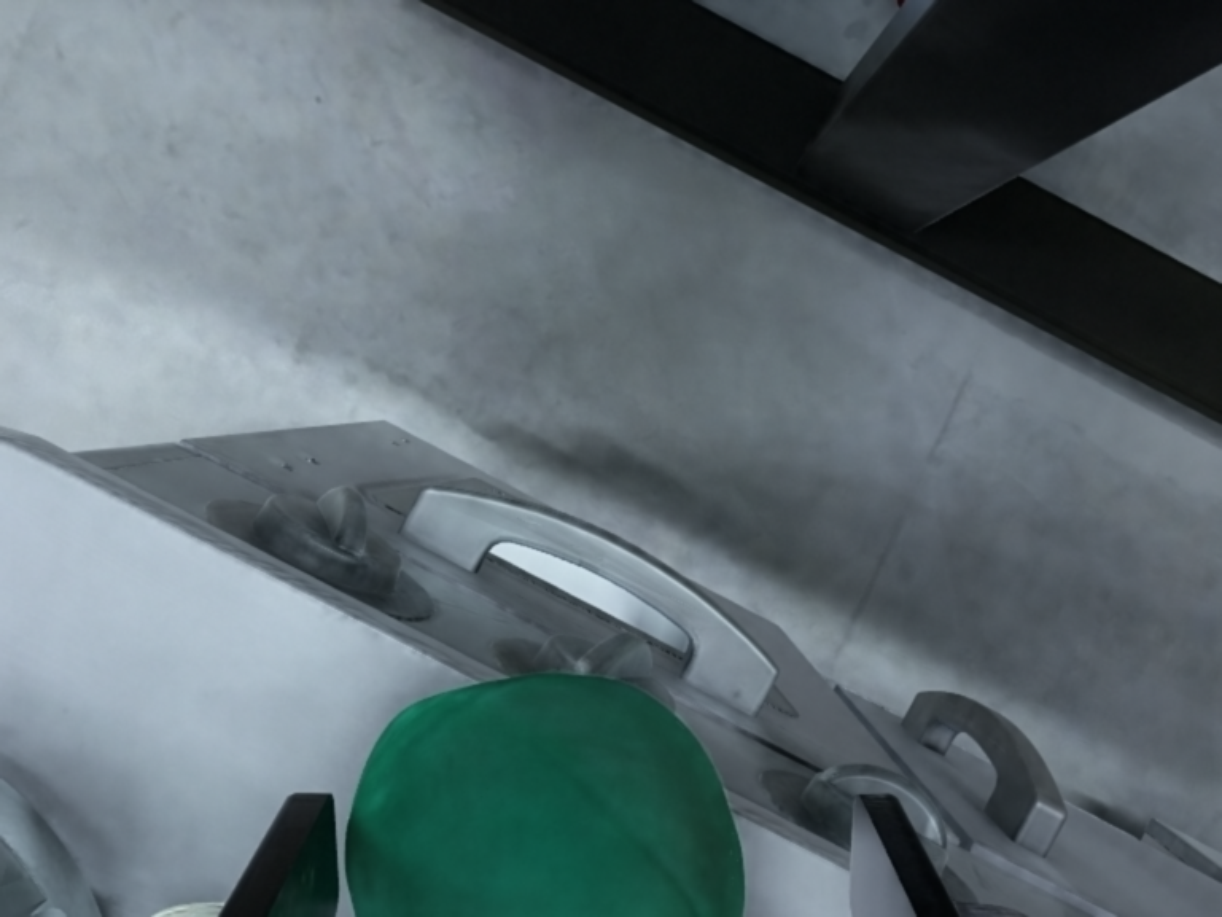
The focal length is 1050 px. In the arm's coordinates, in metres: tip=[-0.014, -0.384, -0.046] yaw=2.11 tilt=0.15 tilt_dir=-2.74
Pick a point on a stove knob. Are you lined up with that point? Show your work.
Stove knob: at (374, 567)
Spot straight below the gripper: (589, 763)
Gap right in the image ≈ -0.050 m
Gap up in the image ≈ 0.032 m
Image right, in the arm's axes = (cos(yaw), sin(yaw)) = (cos(2.11), sin(2.11)) = (-0.513, 0.858)
Image up, in the arm's axes = (-sin(yaw), cos(yaw)) = (-0.858, -0.513)
Move = gap right × image right + gap up × image up = -0.050 × (-0.513, 0.858) + 0.032 × (-0.858, -0.513) = (-0.002, -0.059) m
Target = tip + move = (-0.014, -0.384) + (-0.002, -0.059) = (-0.016, -0.443) m
Length of the move = √((-0.002)² + (-0.059)²) = 0.059 m
Lined up (within 0.02 m)? 0.059 ≥ 0.02, so no
